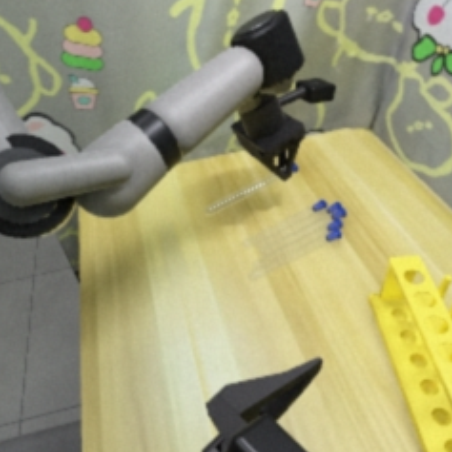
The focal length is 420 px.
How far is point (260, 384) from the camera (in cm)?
25.2
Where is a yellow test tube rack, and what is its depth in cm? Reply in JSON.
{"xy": [407, 319], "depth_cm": 51.8}
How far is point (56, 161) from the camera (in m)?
0.337
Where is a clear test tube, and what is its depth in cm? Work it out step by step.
Position in the image: (208, 212)
Edges: (204, 213), (278, 175)
Apparent size = sqrt((278 - 204)**2 + (213 - 175)**2) = 83 px
Actual size ~ 12.9 cm
Depth = focal length * actual size / apparent size = 420 * 12.9 / 83 = 65.3 cm
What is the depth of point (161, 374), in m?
0.513
